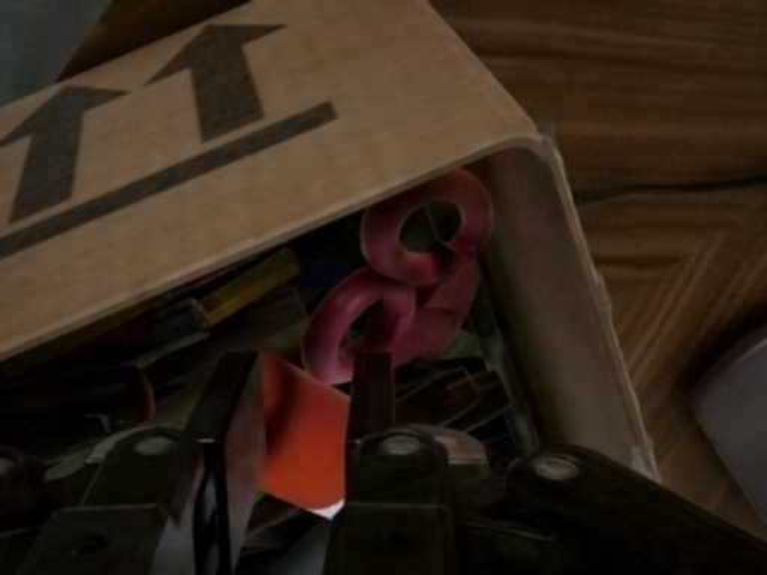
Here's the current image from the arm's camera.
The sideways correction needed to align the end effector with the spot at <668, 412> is 4.6 in to the right.
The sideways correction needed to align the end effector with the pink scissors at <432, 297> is 0.9 in to the right.
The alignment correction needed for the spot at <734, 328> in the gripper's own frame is 5.3 in to the right and 1.3 in down.
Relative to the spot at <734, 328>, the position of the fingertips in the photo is lower.
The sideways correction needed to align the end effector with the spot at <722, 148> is 4.5 in to the right.
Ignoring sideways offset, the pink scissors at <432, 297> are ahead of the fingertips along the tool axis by 1.2 in.
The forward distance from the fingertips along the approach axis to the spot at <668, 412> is 6.1 in.
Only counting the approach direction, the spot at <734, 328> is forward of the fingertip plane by 5.8 in.
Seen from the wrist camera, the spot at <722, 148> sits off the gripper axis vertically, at 1.2 in up.
